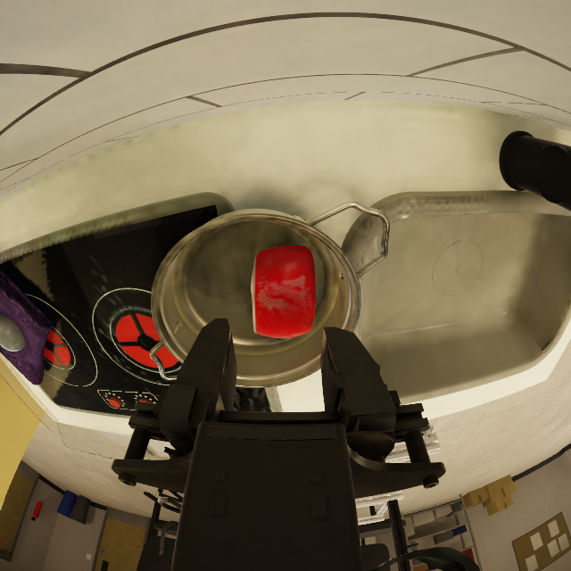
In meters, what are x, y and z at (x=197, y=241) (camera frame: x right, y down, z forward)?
(-0.044, -0.022, 0.137)

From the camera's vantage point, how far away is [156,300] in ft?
0.40

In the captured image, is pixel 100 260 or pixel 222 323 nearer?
pixel 222 323

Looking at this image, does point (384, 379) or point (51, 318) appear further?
point (384, 379)

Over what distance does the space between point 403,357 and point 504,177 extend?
7.19 inches

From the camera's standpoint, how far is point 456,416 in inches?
58.85

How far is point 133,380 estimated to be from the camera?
0.669 feet

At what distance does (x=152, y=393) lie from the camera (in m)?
0.21

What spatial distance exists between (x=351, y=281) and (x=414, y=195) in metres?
0.06

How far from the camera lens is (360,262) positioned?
0.486ft

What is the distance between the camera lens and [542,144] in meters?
0.09

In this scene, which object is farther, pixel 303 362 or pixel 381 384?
pixel 303 362

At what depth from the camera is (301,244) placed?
144mm

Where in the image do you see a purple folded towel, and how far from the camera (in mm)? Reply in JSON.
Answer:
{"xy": [35, 331], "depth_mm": 159}

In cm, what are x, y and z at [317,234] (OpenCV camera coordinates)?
(1.3, -2.0, 11.1)

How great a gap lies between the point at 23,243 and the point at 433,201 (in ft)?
0.86

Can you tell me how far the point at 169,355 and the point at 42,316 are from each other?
0.11 meters

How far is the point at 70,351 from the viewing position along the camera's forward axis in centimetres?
18.9

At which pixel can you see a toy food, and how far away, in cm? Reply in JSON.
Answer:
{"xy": [274, 270], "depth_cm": 11.9}
